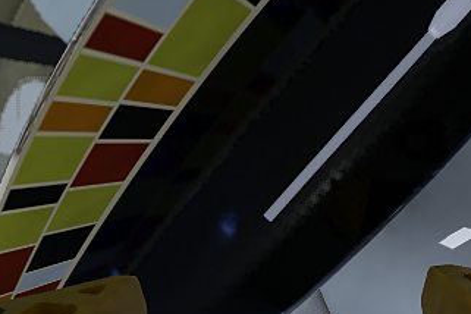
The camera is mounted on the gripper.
Relative to where the hand is now, is point 41,25 left or right?
Confirmed: left.
Point 41,25: how far in front of the fingers, along the direction the hand points?
I'd say 1.9 in.
For alignment with point 41,25, how much vertical motion in the tool frame does the gripper need?
A correction of 2.5 in up.
